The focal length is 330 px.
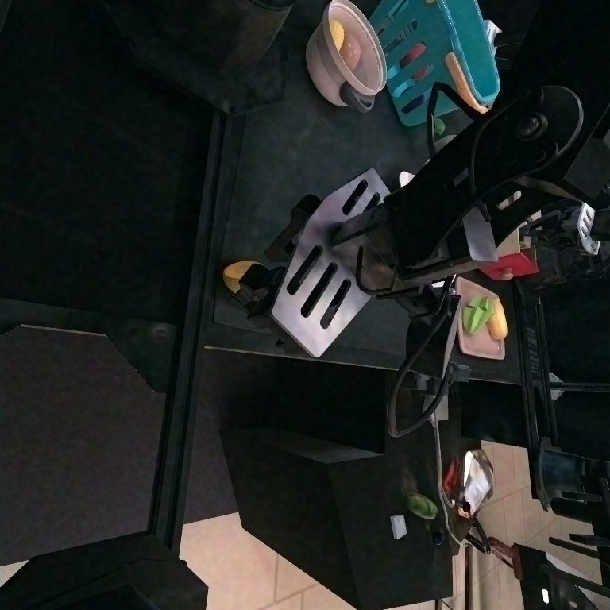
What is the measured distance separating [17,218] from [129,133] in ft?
0.371

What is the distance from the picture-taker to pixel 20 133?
9.05 inches

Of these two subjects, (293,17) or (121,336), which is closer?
(121,336)

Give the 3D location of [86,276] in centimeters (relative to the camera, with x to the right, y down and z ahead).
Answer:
(-16.2, -2.1, 24.4)

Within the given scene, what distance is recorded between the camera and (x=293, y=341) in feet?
0.602

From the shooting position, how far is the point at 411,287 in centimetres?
19.8

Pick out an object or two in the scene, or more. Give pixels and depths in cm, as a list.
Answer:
- green toy food (472, 322): 61.7 cm
- pink toy pot (333, 71): 41.3 cm

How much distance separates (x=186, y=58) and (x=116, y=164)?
0.390 feet

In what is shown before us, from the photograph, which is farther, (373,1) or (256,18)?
(373,1)

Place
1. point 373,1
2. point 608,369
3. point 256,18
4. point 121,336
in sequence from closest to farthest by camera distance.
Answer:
point 121,336 < point 256,18 < point 373,1 < point 608,369

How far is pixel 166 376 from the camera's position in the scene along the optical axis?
0.268m

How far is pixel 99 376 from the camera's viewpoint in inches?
34.64

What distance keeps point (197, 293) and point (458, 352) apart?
1.690 feet

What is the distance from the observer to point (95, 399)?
867 millimetres

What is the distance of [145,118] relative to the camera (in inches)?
11.40

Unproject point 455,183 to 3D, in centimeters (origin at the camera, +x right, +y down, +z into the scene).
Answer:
(6.6, -5.3, 14.4)

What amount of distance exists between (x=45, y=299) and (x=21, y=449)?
0.791 m

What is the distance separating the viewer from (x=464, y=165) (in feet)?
0.415
